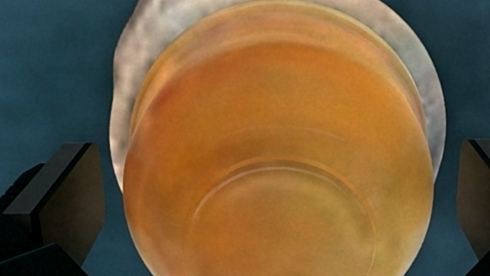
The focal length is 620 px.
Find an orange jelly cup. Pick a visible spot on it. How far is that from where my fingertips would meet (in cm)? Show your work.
Where the fingertips would meet: pixel (279, 167), depth ≈ 15.5 cm
Orange jelly cup: pixel (228, 174), depth ≈ 11.5 cm
Forward = object depth - fingertip depth = 11.5 - 15.5 = -4.0 cm
Right of the fingertips ≈ -1.0 cm
Down from the fingertips ≈ -0.3 cm
Total distance = √(forward² + right² + down²) = √((-4.0)² + (-1.0)² + (-0.3)²) = 4.1 cm
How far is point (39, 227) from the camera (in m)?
0.112
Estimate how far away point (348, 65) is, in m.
0.128
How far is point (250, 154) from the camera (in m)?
0.115
